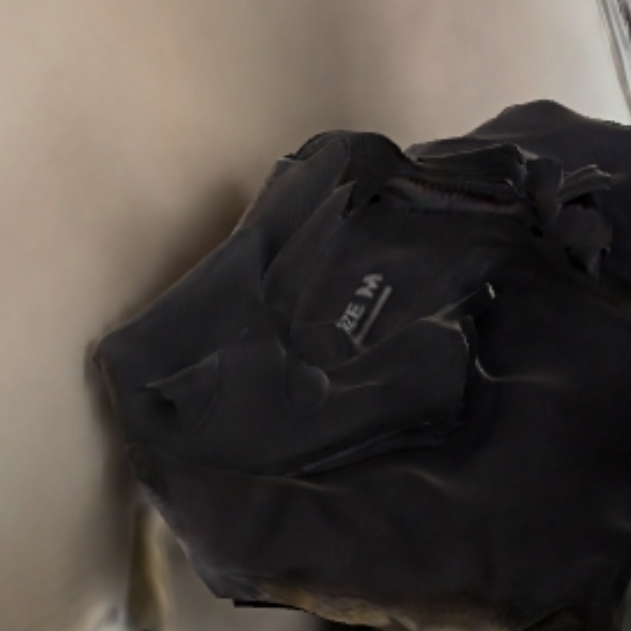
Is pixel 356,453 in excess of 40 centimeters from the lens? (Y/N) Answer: Y
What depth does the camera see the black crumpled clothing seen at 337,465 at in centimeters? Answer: Maybe 87.1 centimeters.
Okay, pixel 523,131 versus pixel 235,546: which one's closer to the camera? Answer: Pixel 235,546 is closer.
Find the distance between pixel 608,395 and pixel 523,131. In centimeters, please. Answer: Around 18.2 centimeters, point to point.
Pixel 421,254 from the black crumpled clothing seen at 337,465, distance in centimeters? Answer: ~10.0 centimeters
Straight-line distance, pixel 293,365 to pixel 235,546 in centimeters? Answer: They're about 8.2 centimeters apart.
